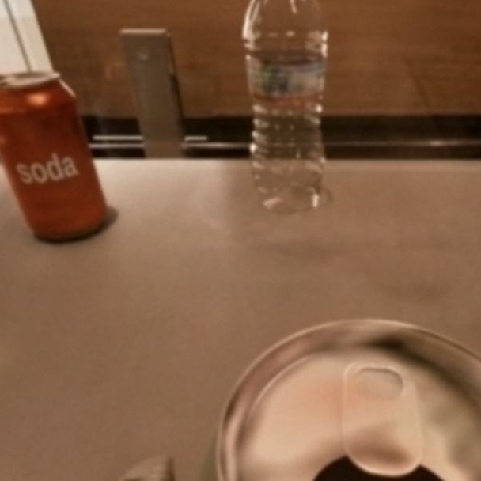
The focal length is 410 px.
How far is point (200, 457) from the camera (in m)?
0.19
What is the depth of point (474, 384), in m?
0.08
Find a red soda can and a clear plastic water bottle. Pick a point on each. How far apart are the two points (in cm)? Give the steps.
Red soda can: pixel (46, 172), depth ~ 31.0 cm
Clear plastic water bottle: pixel (282, 104), depth ~ 32.4 cm
Difference in the image plane ~ 18.7 cm
Depth difference = 32.4 - 31.0 = 1.4 cm
Distance = sqrt(difference in the image plane**2 + depth difference**2) = sqrt(18.7**2 + 1.4**2) = 18.8 cm
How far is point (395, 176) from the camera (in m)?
0.46
